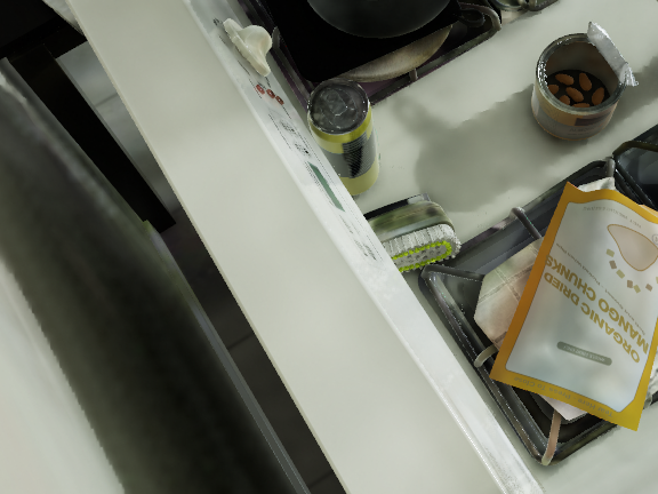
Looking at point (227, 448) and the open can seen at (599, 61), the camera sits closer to the open can seen at (599, 61).
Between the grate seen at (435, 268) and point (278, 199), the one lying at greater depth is the grate seen at (435, 268).
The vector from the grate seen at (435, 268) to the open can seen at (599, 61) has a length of 0.267 metres.
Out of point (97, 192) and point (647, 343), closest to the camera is point (647, 343).
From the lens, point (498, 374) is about 0.812 metres away.
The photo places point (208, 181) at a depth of 0.655 metres.
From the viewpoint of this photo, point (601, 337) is 0.775 metres away.
